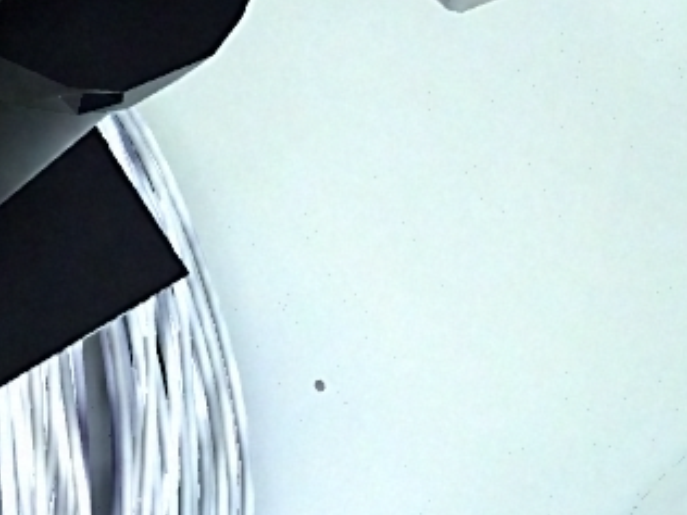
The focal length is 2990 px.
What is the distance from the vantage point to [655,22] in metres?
0.68

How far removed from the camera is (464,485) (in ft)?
2.02

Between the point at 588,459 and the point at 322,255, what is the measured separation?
73mm

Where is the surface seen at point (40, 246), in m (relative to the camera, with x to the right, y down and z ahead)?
(-0.046, -0.002, 0.449)

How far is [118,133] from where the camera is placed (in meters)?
0.59

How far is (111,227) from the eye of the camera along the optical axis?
45.8cm

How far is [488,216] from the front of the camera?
63.8 centimetres

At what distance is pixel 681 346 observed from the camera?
654 millimetres

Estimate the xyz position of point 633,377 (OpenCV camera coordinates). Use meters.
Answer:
(0.062, 0.026, 0.645)

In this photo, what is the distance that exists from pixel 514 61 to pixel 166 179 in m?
0.10

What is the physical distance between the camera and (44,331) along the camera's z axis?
0.44m

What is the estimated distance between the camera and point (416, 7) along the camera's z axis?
64.4 cm

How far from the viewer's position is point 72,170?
1.501 ft

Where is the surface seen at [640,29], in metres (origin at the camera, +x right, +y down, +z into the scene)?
(0.066, -0.051, 0.674)
